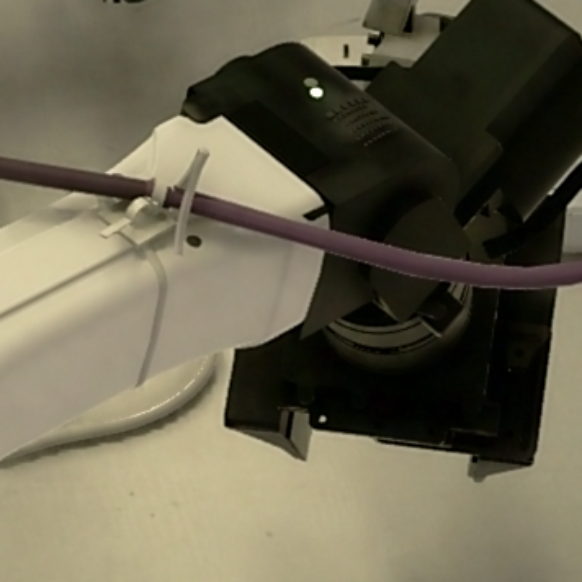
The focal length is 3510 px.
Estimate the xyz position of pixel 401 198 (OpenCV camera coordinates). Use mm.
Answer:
(34, -29, 1095)

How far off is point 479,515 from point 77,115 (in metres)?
0.274

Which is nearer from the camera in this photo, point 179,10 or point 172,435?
point 172,435

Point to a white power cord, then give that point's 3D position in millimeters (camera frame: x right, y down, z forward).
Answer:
(59, 437), at (-96, 61, 1459)

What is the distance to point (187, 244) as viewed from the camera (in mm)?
1042

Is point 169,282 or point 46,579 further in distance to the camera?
point 46,579

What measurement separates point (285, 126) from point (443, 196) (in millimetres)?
62

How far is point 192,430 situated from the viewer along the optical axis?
4.812 ft

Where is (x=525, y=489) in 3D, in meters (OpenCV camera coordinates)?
(0.097, 0.082, 1.444)

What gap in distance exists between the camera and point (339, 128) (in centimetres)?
109.3

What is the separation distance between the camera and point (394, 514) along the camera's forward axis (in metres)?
1.440

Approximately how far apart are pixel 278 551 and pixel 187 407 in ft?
0.265

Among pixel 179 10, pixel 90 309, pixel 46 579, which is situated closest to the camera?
pixel 90 309

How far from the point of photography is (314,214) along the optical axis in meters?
1.064

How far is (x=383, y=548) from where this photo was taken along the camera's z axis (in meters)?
1.431

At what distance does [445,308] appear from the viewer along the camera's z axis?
1.158 meters

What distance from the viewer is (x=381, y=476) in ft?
4.759

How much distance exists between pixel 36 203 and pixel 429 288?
435 mm
